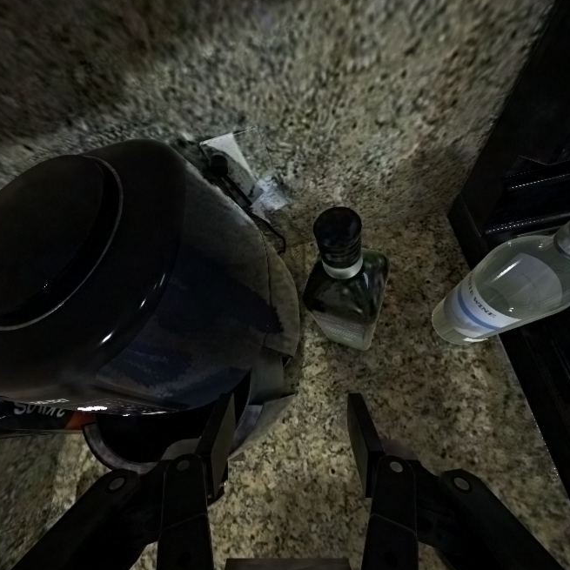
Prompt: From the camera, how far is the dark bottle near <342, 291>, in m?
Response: Roughly 0.213 m.

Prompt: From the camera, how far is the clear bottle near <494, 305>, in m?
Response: Roughly 0.229 m.

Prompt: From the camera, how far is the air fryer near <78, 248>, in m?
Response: Roughly 0.170 m.

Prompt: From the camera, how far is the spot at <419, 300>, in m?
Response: Roughly 0.419 m.

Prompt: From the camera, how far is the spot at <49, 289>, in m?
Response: Roughly 0.175 m.

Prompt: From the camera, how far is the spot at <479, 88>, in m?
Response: Roughly 0.267 m.

